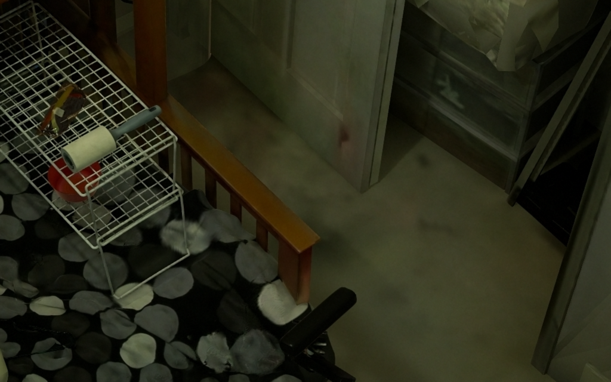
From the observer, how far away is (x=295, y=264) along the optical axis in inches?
131.26

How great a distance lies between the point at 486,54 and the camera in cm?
415.7

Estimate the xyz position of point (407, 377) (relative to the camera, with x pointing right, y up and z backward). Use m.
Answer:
(0.291, -0.530, -4.177)

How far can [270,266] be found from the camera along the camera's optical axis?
3436 mm

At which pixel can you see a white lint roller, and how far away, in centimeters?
(87, 146), 308.0 centimeters

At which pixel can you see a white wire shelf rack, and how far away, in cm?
[154,203], 327.4 cm

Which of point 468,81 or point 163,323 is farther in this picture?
point 468,81

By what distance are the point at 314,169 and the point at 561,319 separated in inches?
41.02

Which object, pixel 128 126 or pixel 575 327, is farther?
pixel 575 327

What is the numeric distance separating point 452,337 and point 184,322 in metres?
1.198

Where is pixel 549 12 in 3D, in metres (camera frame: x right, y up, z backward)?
(0.672, 0.491, -4.044)

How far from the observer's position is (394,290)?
4.384 meters

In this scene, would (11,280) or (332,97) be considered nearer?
(11,280)

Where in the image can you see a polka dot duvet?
(216, 224)

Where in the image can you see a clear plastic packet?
(60,105)

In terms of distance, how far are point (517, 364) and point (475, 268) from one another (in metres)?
0.360

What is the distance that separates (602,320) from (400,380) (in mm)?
617

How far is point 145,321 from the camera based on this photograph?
3.286m

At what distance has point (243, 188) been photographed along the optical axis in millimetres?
3372

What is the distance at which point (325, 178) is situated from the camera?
4670mm

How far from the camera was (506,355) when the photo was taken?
4250mm
